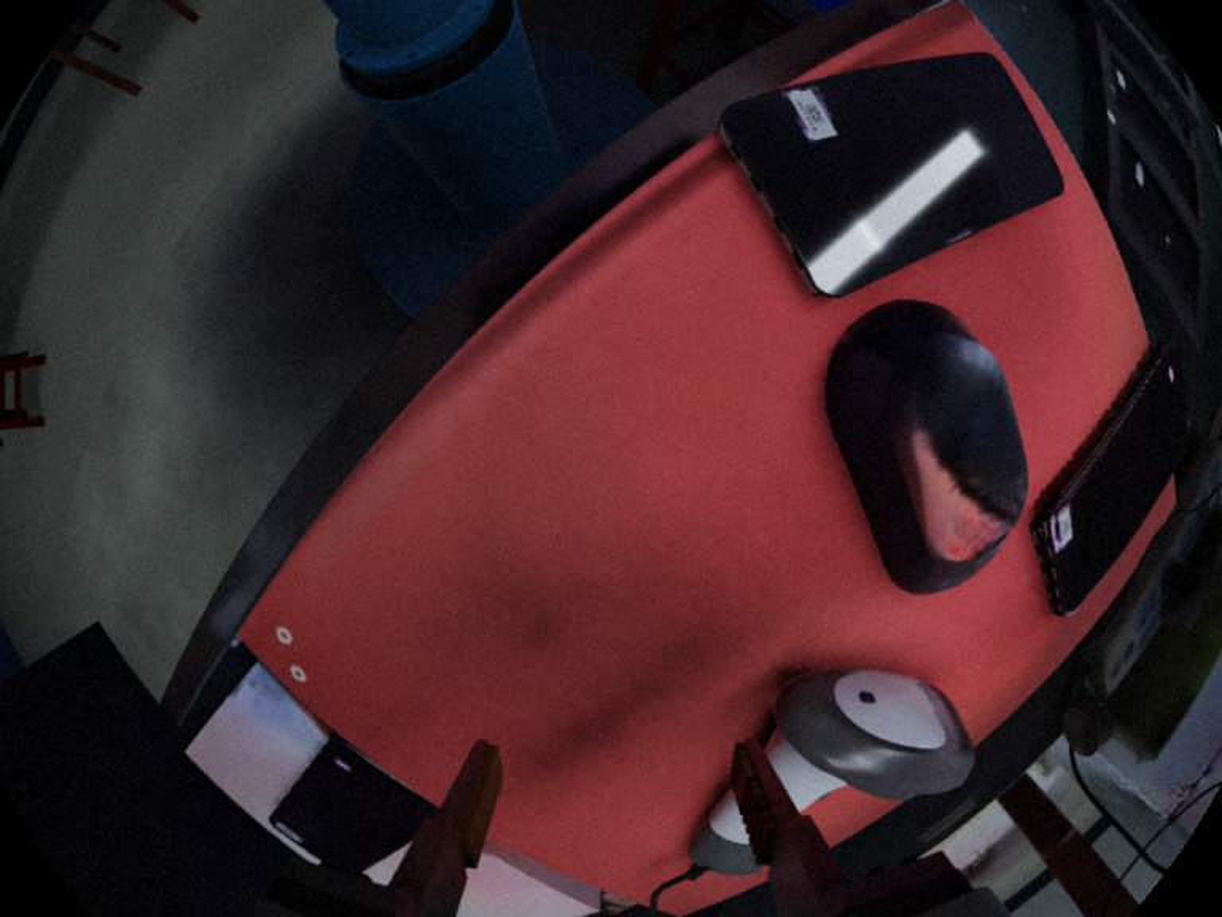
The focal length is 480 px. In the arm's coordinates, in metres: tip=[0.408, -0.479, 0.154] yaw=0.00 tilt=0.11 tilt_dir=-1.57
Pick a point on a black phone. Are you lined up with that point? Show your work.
Black phone: at (826, 172)
Where the gripper would land: (615, 657)
Error right in the image ~ 0.076 m
Error up in the image ~ 0.186 m
Image right, in the arm's axes = (cos(yaw), sin(yaw)) = (cos(0.00), sin(0.00)) = (1.000, 0.000)
Image up, in the arm's axes = (-sin(yaw), cos(yaw)) = (0.000, 1.000)
Move = error right * image right + error up * image up = 0.076 * (1.000, 0.000) + 0.186 * (0.000, 1.000) = (0.076, 0.186) m
Goal = tip + move = (0.408, -0.479) + (0.076, 0.186) = (0.484, -0.293) m
Length of the move = sqrt(0.076**2 + 0.186**2) = 0.201 m
Lined up (within 0.02 m)? 0.201 >= 0.02, so no
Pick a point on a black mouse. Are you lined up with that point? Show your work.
Black mouse: at (952, 400)
Where the gripper would land: (615, 657)
Error right in the image ~ 0.106 m
Error up in the image ~ 0.107 m
Image right, in the arm's axes = (cos(yaw), sin(yaw)) = (cos(0.00), sin(0.00)) = (1.000, 0.000)
Image up, in the arm's axes = (-sin(yaw), cos(yaw)) = (0.000, 1.000)
Move = error right * image right + error up * image up = 0.106 * (1.000, 0.000) + 0.107 * (0.000, 1.000) = (0.106, 0.107) m
Goal = tip + move = (0.408, -0.479) + (0.106, 0.107) = (0.514, -0.372) m
Length of the move = sqrt(0.106**2 + 0.107**2) = 0.151 m
Lined up (within 0.02 m)? 0.151 >= 0.02, so no
